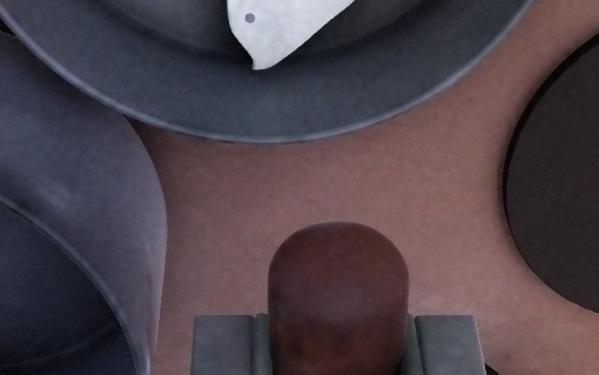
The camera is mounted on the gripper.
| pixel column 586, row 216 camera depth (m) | 0.256 |
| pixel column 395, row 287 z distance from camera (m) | 0.127 |
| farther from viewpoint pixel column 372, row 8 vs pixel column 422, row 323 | pixel column 372, row 8 |
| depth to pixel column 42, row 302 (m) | 0.266 |
